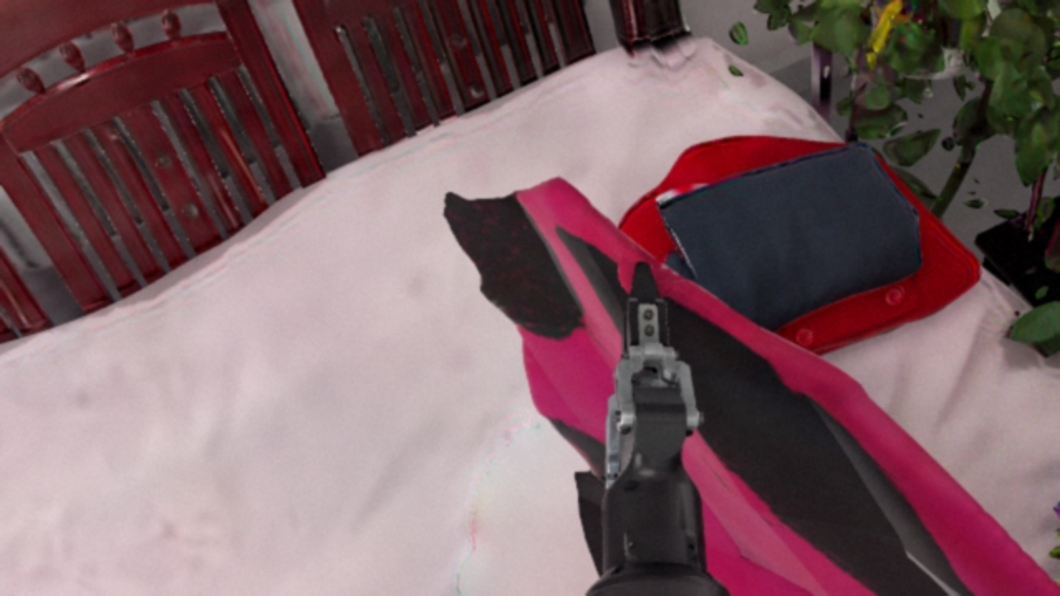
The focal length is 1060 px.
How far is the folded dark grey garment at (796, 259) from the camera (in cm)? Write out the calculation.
Real size ≈ 20.3 cm
Endpoints: (772, 163), (810, 312)
Apparent size = √((810 - 772)² + (312 - 163)²) = 154 px
Distance from the camera = focal length × real size / apparent size = 1060 × 20.3 / 154 = 139.7 cm
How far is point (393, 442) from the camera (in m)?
1.435
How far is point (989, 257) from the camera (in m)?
1.506
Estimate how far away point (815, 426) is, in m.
0.579
